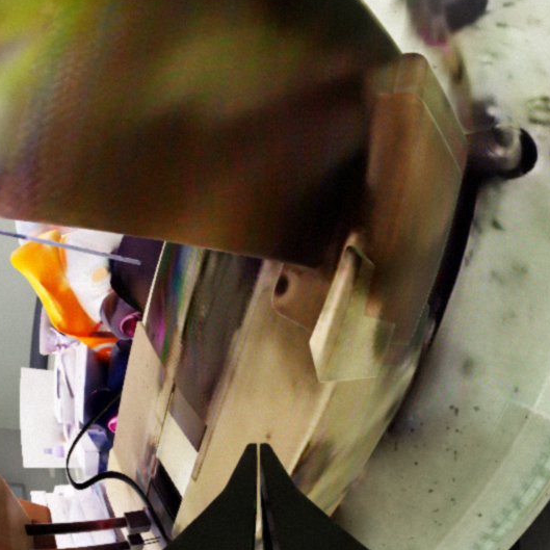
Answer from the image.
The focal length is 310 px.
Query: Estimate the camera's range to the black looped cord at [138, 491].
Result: ~20.3 cm
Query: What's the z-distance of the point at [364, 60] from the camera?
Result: ~10.4 cm
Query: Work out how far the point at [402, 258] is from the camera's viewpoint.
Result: ~11.3 cm
